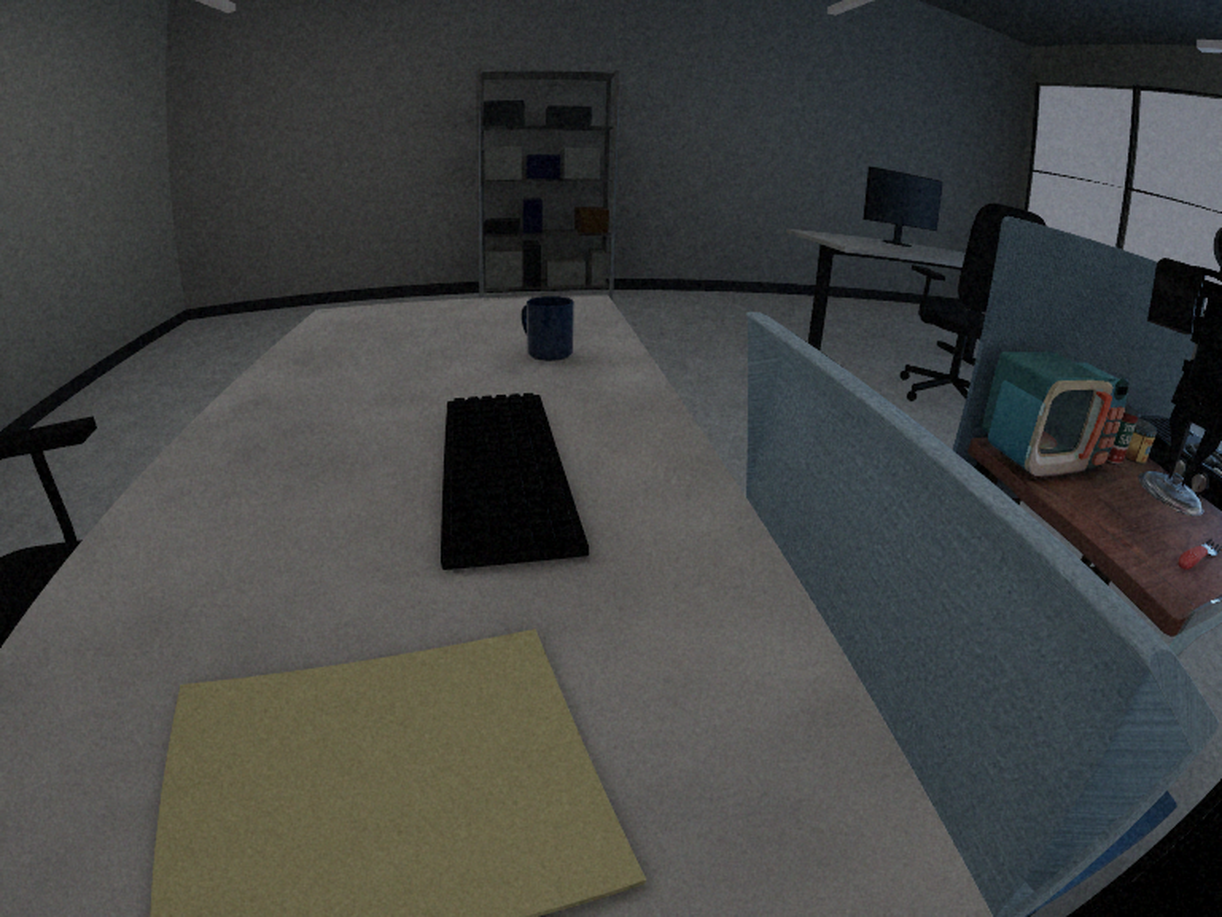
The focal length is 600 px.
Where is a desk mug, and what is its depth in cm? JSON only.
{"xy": [552, 339], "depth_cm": 97.3}
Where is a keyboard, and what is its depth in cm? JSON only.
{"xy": [516, 489], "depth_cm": 58.4}
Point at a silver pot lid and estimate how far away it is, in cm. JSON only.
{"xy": [1151, 483], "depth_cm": 46.2}
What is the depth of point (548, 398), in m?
0.845
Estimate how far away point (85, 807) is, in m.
0.235
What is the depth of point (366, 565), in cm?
49.6
